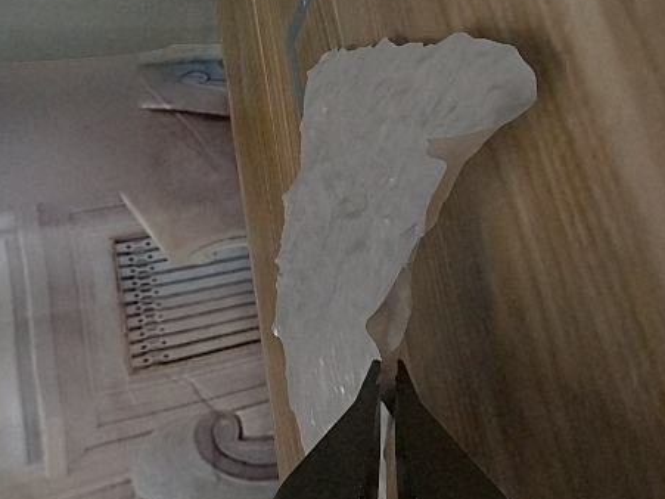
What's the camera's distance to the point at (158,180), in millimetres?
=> About 672 mm.
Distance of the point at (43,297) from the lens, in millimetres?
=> About 633 mm.
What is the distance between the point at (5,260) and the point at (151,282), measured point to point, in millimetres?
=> About 137 mm.
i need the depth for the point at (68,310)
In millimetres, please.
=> About 633 mm.
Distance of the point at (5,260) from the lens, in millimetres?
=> About 634 mm.
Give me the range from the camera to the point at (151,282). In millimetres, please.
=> About 658 mm.
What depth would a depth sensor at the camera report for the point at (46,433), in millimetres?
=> About 599 mm.
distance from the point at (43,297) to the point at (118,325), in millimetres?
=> About 77 mm.
